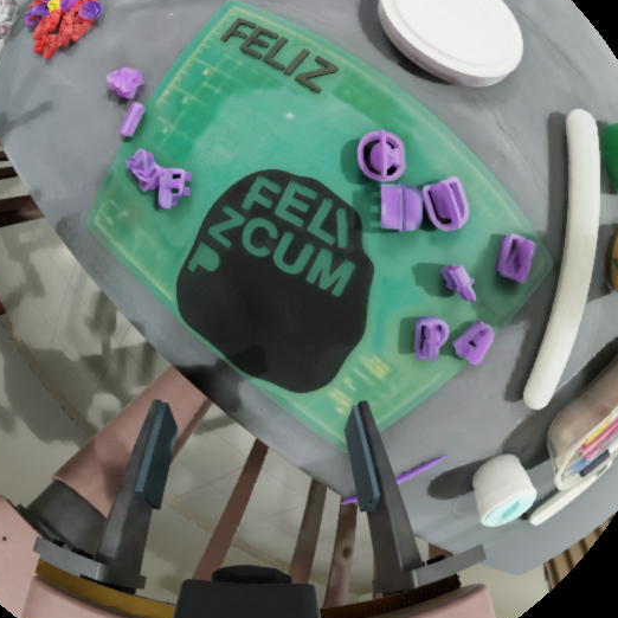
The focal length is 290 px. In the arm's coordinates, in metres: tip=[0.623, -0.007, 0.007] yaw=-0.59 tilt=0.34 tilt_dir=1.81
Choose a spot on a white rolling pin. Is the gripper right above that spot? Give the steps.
White rolling pin: pixel (583, 214)
Spot straight below the gripper: (292, 341)
Gap right in the image ≈ 0.194 m
Gap up in the image ≈ 0.105 m
Image right, in the arm's axes = (cos(yaw), sin(yaw)) = (cos(-0.59), sin(-0.59)) = (0.831, -0.556)
Image up, in the arm's axes = (-sin(yaw), cos(yaw)) = (0.556, 0.831)
Move = gap right × image right + gap up × image up = 0.194 × (0.831, -0.556) + 0.105 × (0.556, 0.831) = (0.220, -0.021) m
Target = tip + move = (0.623, -0.007) + (0.220, -0.021) = (0.843, -0.028) m
Length of the move = √(0.220² + (-0.021)²) = 0.221 m
Lined up (within 0.02 m)? 0.221 ≥ 0.02, so no
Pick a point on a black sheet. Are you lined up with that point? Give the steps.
Black sheet: pixel (266, 311)
Spot straight below the gripper: (292, 341)
Gap right in the image ≈ -0.018 m
Gap up in the image ≈ 0.019 m
Image right, in the arm's axes = (cos(yaw), sin(yaw)) = (cos(-0.59), sin(-0.59)) = (0.831, -0.556)
Image up, in the arm's axes = (-sin(yaw), cos(yaw)) = (0.556, 0.831)
Move = gap right × image right + gap up × image up = -0.018 × (0.831, -0.556) + 0.019 × (0.556, 0.831) = (-0.004, 0.026) m
Target = tip + move = (0.623, -0.007) + (-0.004, 0.026) = (0.619, 0.019) m
Length of the move = √((-0.004)² + 0.026²) = 0.026 m
Lined up (within 0.02 m)? 0.026 ≥ 0.02, so no
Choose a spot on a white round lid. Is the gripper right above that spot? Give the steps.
White round lid: pixel (431, 23)
Spot straight below the gripper: (292, 341)
Gap right in the image ≈ 0.086 m
Gap up in the image ≈ 0.212 m
Image right, in the arm's axes = (cos(yaw), sin(yaw)) = (cos(-0.59), sin(-0.59)) = (0.831, -0.556)
Image up, in the arm's axes = (-sin(yaw), cos(yaw)) = (0.556, 0.831)
Move = gap right × image right + gap up × image up = 0.086 × (0.831, -0.556) + 0.212 × (0.556, 0.831) = (0.189, 0.128) m
Target = tip + move = (0.623, -0.007) + (0.189, 0.128) = (0.812, 0.121) m
Length of the move = √(0.189² + 0.128²) = 0.228 m
Lined up (within 0.02 m)? 0.228 ≥ 0.02, so no
